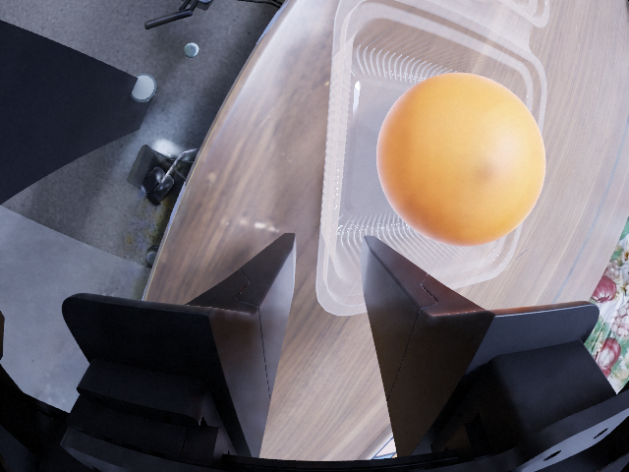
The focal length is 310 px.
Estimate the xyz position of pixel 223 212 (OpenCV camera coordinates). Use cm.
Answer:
(-4.1, -1.1, 13.7)

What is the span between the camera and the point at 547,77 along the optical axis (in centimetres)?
18.0

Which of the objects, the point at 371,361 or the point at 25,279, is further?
the point at 25,279

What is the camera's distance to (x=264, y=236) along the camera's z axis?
0.15 meters

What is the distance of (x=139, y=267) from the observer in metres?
0.94

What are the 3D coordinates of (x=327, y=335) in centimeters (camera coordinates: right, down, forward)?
(0.9, 6.4, 19.3)

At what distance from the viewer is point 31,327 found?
464 mm

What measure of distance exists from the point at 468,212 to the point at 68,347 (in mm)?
759

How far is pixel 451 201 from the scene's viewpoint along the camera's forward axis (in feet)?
0.32

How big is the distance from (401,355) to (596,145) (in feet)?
1.27

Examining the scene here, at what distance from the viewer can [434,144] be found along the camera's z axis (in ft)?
0.31

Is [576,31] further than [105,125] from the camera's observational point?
No

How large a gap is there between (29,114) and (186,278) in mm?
211

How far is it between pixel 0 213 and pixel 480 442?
1.22 m

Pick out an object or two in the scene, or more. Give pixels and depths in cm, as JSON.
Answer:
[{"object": "orange ball", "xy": [462, 182], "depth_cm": 9.3}]

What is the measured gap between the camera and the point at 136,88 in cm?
49.8

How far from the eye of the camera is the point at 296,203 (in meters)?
0.15
